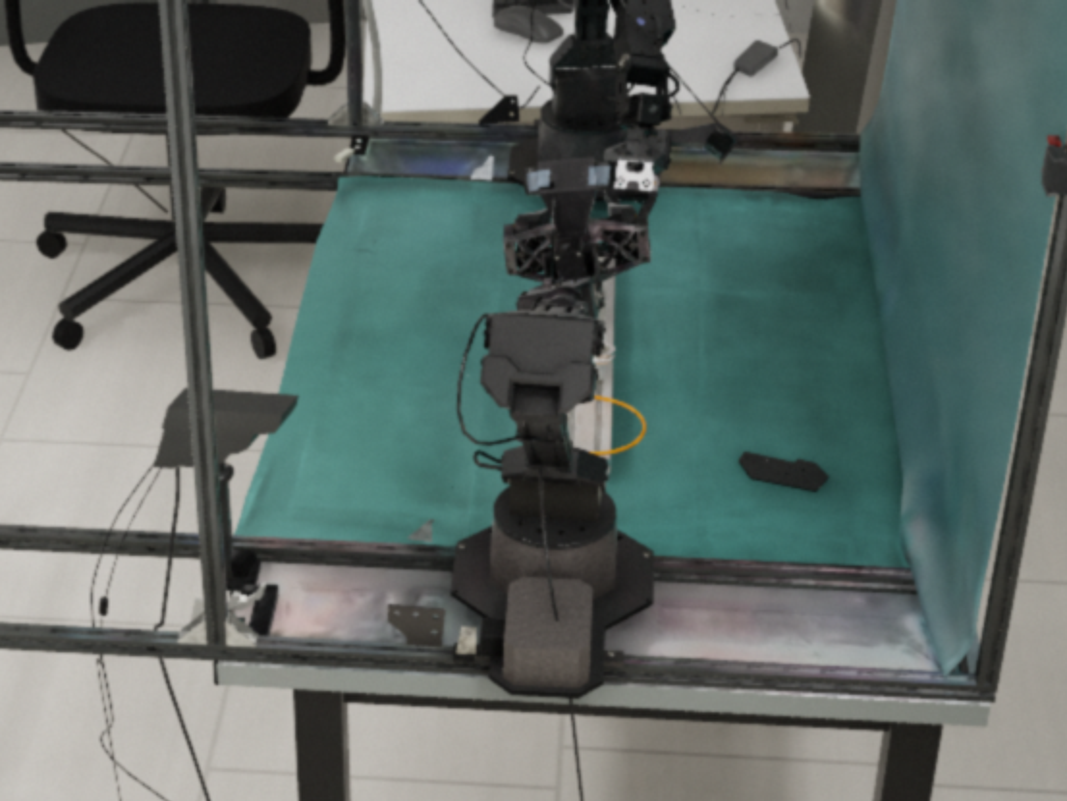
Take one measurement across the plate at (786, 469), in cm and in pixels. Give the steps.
Real size ≈ 9.9 cm
Edge pixels: (739, 462), (827, 479)
Size in the image = √((827 - 739)² + (479 - 462)²) = 90 px
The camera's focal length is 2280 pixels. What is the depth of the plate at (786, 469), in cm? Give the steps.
Distance from the camera = focal length · real size / size in the image = 2280 · 9.9 / 90 = 250.8 cm
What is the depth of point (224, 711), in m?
3.355
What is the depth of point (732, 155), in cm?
317.1
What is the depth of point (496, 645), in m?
2.204
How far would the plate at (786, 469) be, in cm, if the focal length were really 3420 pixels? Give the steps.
Distance from the camera = focal length · real size / size in the image = 3420 · 9.9 / 90 = 376.2 cm
